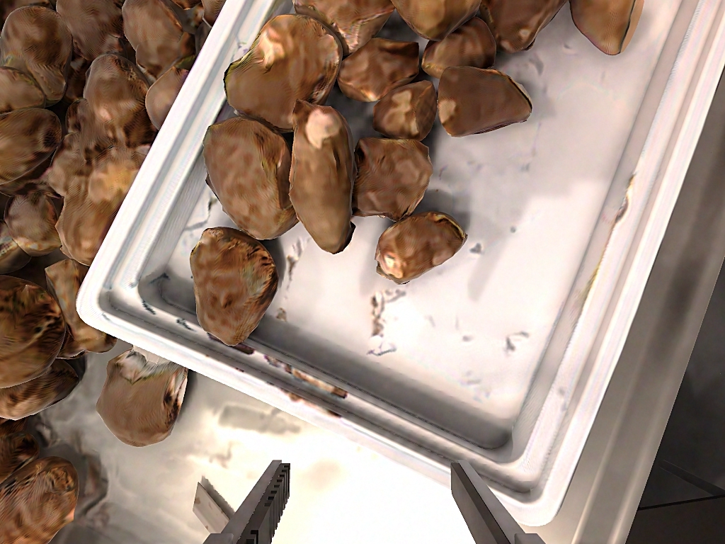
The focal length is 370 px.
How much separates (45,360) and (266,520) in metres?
0.191

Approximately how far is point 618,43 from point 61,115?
39.3cm

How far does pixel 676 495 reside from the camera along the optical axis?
0.980 metres

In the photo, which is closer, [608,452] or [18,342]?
[18,342]

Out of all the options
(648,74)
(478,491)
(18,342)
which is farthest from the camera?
(648,74)

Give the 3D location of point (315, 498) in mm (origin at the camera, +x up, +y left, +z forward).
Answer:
(-150, 31, 248)

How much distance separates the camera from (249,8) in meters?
0.244

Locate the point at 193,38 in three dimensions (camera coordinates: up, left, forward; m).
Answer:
(0.168, 0.121, 0.268)

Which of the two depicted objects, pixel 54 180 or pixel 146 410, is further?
pixel 54 180

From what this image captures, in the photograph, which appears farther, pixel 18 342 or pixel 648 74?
pixel 648 74

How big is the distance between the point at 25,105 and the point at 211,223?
0.127 m

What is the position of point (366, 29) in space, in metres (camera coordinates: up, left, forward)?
(0.156, -0.002, 0.240)

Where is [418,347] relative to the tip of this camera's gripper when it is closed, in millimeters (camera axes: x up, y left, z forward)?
(30, -34, 101)

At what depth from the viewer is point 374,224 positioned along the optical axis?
254 millimetres

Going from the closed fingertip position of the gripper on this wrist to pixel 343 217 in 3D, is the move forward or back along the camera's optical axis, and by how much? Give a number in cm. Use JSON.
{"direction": "forward", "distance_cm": 7.1}

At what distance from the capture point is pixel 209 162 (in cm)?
22.9

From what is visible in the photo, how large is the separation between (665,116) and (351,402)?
259mm

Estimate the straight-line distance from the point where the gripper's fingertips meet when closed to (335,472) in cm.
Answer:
12.1

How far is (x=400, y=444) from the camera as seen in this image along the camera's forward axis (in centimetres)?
20.7

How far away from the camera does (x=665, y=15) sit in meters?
0.262

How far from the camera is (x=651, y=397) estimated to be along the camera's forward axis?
246mm

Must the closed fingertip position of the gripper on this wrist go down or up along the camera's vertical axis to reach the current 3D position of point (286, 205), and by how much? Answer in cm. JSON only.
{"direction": "up", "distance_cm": 12.1}

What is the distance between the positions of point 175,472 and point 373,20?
1.063 ft

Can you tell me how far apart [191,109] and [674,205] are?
0.961 ft

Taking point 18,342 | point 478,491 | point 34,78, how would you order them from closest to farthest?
point 478,491
point 18,342
point 34,78

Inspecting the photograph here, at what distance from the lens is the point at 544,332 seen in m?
0.241

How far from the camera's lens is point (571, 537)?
0.800 feet
